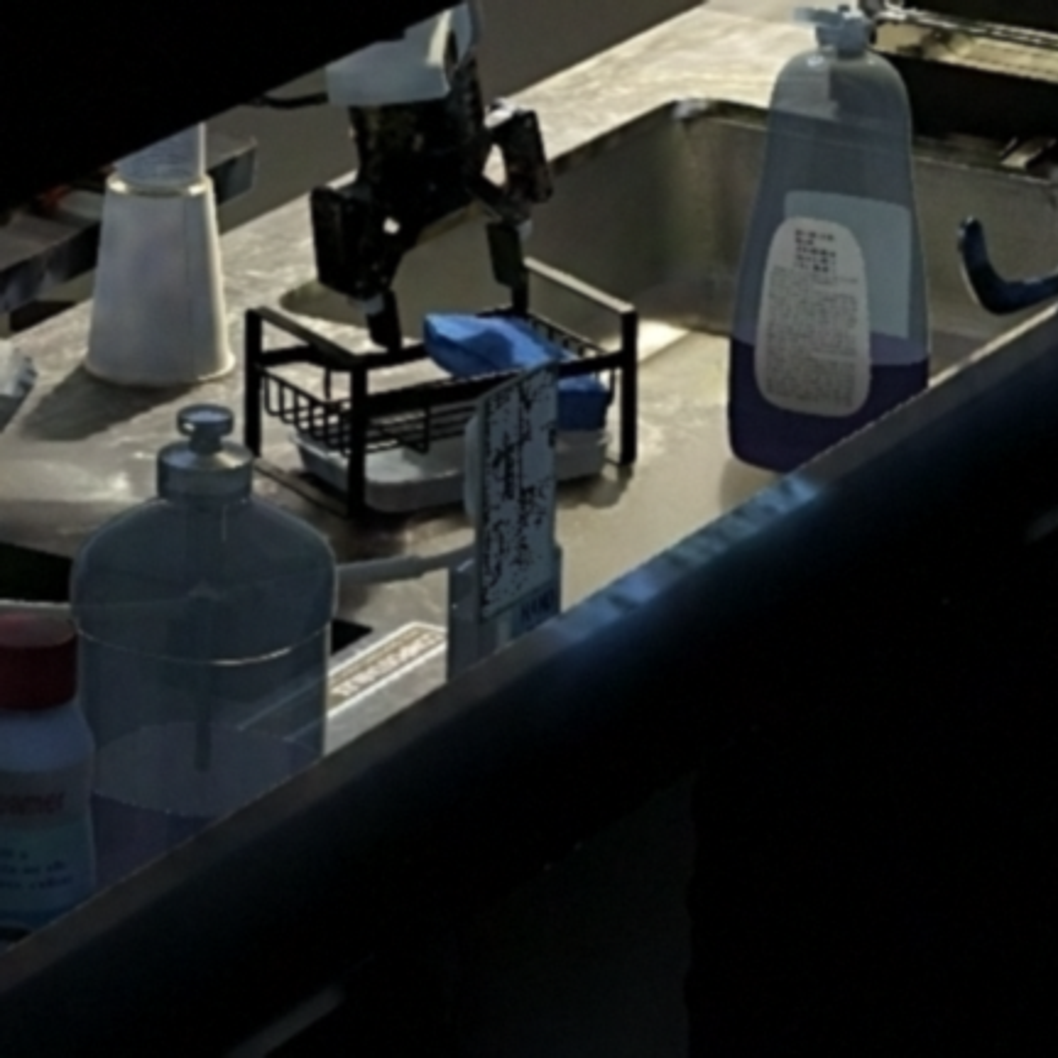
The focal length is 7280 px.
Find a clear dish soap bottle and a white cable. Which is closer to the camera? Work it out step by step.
Clear dish soap bottle: at (826, 145), depth ≈ 395.1 cm
White cable: at (412, 566), depth ≈ 351.8 cm
Comparison: 351.8 < 395.1
Answer: white cable
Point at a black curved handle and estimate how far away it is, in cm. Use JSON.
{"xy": [985, 277], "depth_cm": 413.0}
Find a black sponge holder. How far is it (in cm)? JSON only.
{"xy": [456, 385], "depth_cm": 394.3}
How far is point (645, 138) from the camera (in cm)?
467.3
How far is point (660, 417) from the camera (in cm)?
411.2
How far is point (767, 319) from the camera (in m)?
4.00
